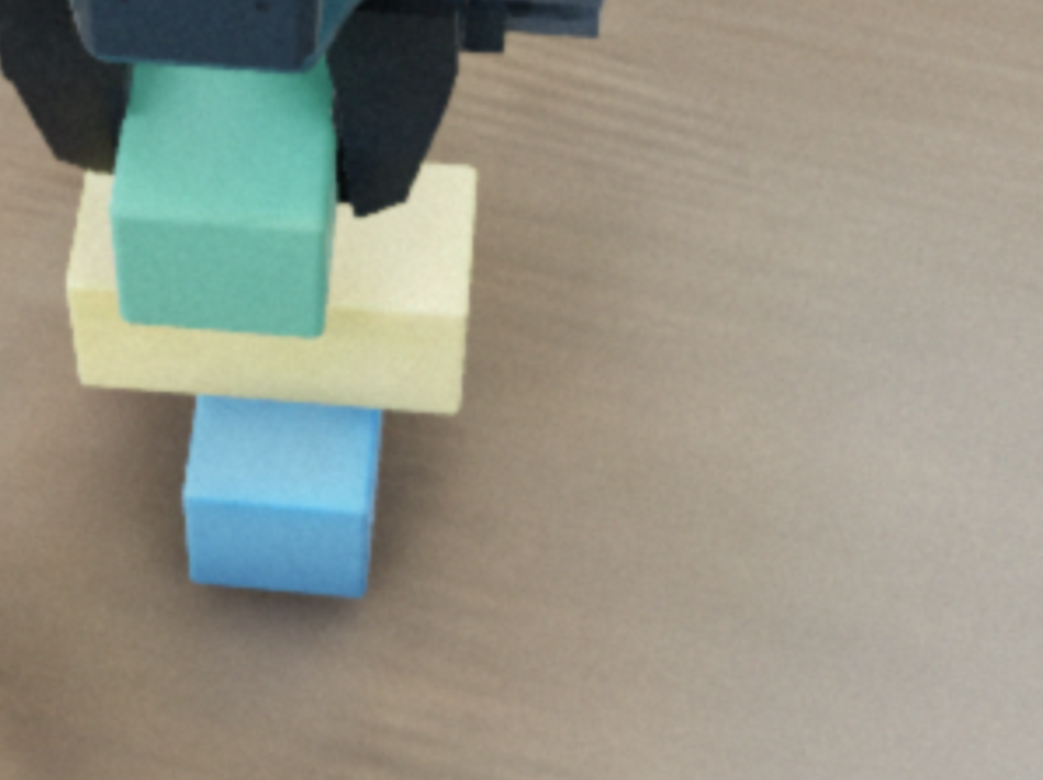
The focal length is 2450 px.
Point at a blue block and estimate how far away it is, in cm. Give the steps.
Location: (306, 491)
Opposite edges: (185, 486), (374, 503)
Apparent size = sqrt((374 - 185)^2 + (503 - 486)^2) = 190 px
Real size ≈ 3.0 cm
Depth = focal length * real size / apparent size = 2450 * 3.0 / 190 = 38.7 cm
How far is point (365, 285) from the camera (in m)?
0.374
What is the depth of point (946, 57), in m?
0.470
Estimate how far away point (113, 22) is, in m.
0.290
